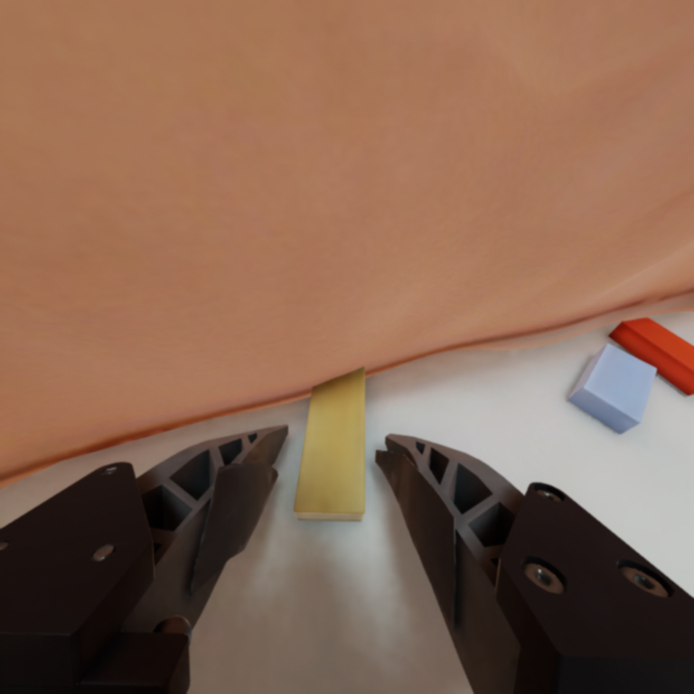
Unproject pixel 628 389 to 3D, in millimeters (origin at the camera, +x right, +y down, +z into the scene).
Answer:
(162, 25, 150)

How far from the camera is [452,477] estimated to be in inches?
2.87

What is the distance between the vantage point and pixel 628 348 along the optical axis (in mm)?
191

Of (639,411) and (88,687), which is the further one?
(639,411)

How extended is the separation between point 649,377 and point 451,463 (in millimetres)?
171

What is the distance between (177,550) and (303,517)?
67 millimetres

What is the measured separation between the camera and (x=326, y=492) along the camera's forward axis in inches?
4.16

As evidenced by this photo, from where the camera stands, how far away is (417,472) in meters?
0.072

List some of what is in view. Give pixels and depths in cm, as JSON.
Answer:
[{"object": "yellow-tan block", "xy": [325, 454], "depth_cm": 11.6}, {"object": "blue block", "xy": [619, 406], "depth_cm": 14.1}]

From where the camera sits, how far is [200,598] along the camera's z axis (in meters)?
0.058

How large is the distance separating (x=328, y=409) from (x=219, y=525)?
73 millimetres

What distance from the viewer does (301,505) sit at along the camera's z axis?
102mm

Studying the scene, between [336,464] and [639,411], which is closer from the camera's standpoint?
[336,464]

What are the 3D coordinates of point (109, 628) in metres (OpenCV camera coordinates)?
(-0.030, 0.036, 0.033)

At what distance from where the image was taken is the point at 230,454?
0.090 m

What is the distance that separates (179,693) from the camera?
0.106 ft

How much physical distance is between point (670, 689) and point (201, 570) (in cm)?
7.4

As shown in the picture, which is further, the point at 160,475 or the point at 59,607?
the point at 160,475
